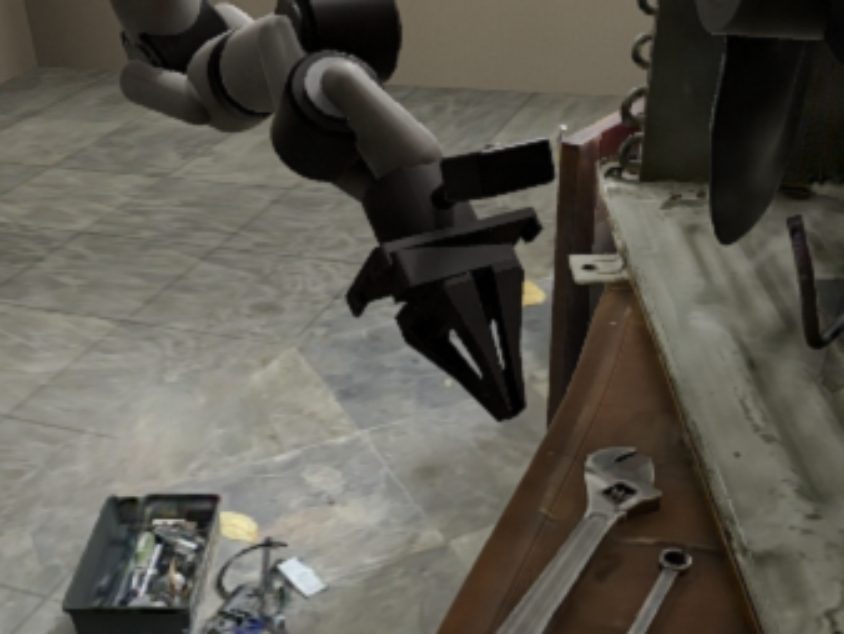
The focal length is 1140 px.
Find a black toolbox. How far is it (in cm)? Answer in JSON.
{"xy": [98, 572], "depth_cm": 195.1}
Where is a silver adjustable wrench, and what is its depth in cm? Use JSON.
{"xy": [618, 492], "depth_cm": 60.5}
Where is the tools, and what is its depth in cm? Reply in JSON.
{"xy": [183, 540], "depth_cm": 198.0}
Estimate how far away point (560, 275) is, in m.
1.443
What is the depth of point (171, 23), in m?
0.870
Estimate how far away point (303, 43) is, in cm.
64.5
